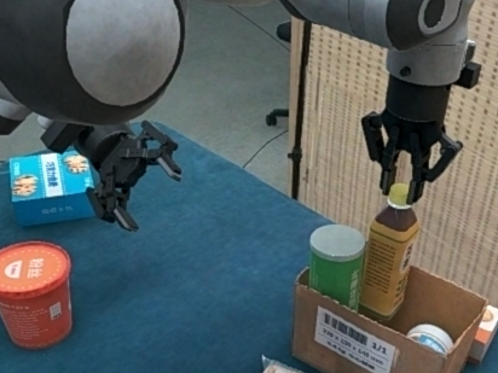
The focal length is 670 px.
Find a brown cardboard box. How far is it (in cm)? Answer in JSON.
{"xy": [314, 342], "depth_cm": 97.4}
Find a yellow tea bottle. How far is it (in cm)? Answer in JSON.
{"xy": [381, 270], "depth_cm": 94.0}
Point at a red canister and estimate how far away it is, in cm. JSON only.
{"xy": [22, 320], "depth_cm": 94.4}
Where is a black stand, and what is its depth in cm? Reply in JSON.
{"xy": [301, 95], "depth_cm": 190.2}
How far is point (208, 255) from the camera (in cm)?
120.0
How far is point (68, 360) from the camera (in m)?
0.97
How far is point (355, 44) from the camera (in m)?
1.98
